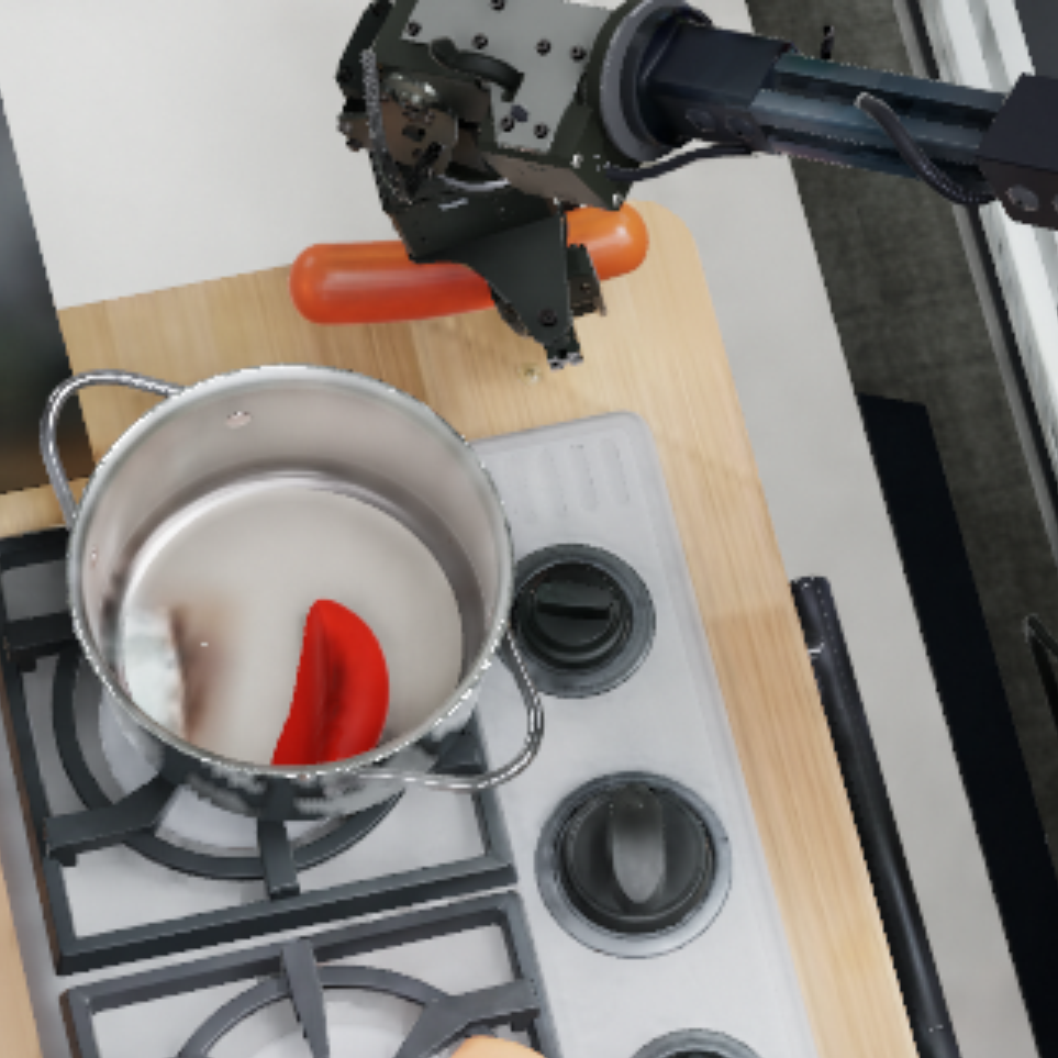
Does the width of the silver metal pot at [176, 548] exceed 0.07 m? (yes/no)
=> Yes
Distance of the silver metal pot at [176, 548] from the lens, in m? A rough figure will do.
=> 1.7 m
Across, is the knob at [634, 888] bigger than 0.02 m? (yes/no)
=> Yes
How far away from the viewer does the knob at [634, 888] sit, in m? A rough figure will do.
=> 1.7 m
